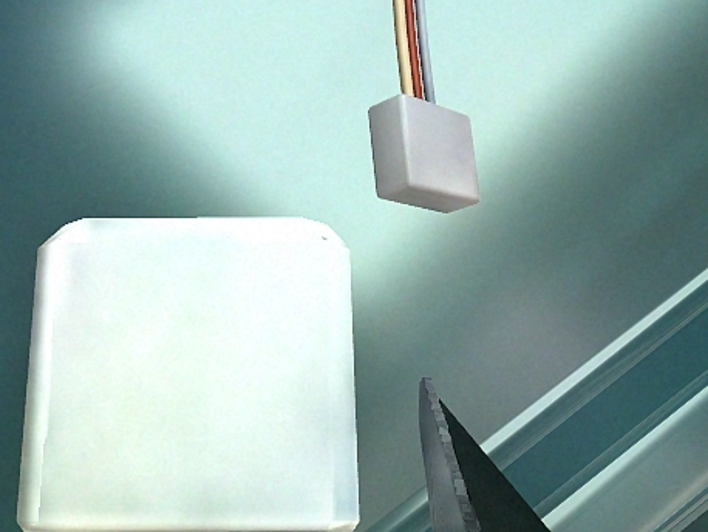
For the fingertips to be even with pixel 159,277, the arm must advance 0.6 centimetres.
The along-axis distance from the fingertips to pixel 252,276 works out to 0.6 centimetres.
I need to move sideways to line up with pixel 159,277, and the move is 0.4 centimetres to the left.
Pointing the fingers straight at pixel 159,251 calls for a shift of 0.4 centimetres to the left and 1.2 centimetres up.
